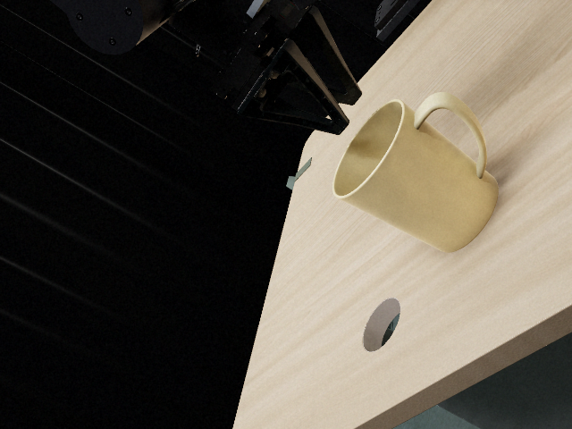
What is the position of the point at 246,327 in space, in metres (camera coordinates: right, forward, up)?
(-0.121, 2.062, -0.343)

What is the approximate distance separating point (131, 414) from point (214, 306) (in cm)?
46.1

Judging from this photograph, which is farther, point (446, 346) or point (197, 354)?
point (197, 354)

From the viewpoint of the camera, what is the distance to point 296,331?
71.9 cm

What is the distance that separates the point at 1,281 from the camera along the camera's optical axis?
1685 millimetres

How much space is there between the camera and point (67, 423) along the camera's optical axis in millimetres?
1548

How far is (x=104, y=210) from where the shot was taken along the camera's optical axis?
6.612ft

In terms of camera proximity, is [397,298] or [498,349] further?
[397,298]

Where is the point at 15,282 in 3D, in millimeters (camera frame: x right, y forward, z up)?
(-675, 1696, -171)

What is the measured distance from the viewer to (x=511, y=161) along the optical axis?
522mm

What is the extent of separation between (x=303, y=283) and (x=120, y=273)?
1.23 m

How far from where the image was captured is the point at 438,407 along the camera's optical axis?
153.6 centimetres

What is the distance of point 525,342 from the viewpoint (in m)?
0.42

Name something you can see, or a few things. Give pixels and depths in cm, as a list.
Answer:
- yellow cup (457, 189): 49.3 cm

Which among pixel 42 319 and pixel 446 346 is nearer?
pixel 446 346

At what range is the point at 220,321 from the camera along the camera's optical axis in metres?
2.01

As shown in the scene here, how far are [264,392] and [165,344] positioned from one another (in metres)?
1.20

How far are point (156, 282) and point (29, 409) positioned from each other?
54.6 centimetres
